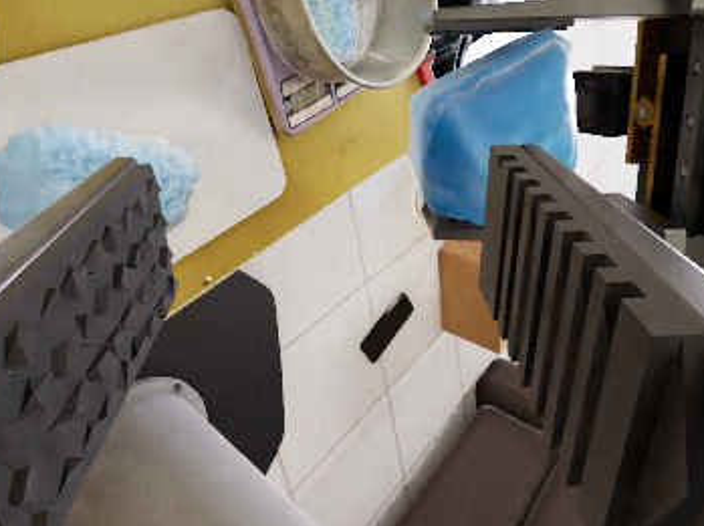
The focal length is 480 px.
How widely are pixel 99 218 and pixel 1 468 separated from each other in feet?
0.076

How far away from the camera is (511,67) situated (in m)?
0.110

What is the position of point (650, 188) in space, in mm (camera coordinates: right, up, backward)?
(96, 26, -150)

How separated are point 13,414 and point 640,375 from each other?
0.157 feet

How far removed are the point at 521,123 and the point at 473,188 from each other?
2.0cm

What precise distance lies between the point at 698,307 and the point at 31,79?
40.4cm

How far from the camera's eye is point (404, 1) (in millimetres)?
472

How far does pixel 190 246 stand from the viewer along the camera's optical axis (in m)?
0.454

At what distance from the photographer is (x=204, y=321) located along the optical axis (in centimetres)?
74.9

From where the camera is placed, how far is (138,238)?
6.3 centimetres

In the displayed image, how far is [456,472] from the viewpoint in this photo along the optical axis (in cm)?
136.7

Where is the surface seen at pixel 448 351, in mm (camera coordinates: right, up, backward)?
(273, -213, -1422)

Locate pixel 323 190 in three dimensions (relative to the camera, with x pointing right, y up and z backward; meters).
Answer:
(-0.033, 0.097, -0.564)

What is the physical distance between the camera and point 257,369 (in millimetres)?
855

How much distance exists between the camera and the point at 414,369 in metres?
1.309

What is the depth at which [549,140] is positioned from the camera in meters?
0.118
